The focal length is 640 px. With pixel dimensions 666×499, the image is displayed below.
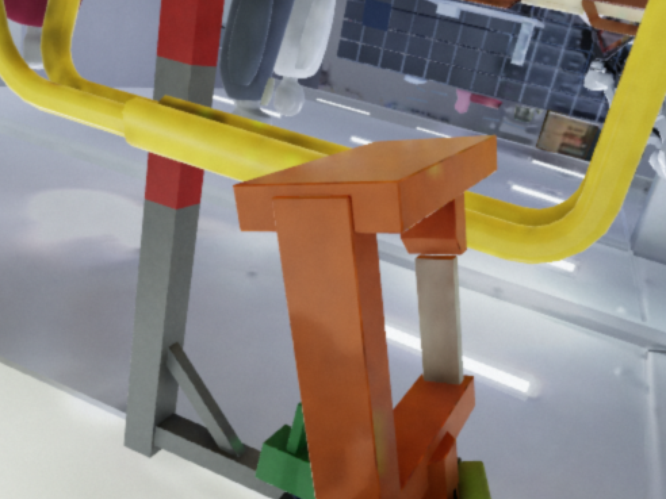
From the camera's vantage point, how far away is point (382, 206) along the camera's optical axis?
9.6cm

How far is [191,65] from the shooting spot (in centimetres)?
43.6

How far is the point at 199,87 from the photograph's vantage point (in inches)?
17.77

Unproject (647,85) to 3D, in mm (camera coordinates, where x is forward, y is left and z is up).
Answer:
(165, -82, 43)

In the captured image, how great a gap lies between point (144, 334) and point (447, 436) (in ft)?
1.336

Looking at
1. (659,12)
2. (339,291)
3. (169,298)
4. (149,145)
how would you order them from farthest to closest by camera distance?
(169,298) > (149,145) > (659,12) > (339,291)

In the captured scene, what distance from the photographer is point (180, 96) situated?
0.445 meters

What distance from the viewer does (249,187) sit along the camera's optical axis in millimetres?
106

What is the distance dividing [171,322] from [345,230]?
431 millimetres

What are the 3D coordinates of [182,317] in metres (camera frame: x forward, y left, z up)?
(0.518, 0.121, -0.055)

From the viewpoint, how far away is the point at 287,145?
232 mm

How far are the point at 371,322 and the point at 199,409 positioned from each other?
442 mm

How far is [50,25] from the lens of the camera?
0.292m

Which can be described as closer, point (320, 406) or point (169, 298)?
point (320, 406)

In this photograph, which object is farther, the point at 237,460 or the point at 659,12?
the point at 237,460

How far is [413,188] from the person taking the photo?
0.099 m

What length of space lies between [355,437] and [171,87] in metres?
0.383

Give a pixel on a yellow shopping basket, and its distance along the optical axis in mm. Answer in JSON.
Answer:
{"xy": [240, 152], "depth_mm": 235}
